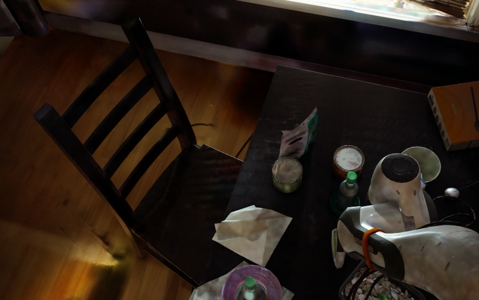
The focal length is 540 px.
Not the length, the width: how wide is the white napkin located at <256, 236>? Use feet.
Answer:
0.5 feet
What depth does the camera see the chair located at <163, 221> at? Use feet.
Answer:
6.1 feet
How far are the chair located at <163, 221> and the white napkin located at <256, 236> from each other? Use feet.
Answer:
1.6 feet
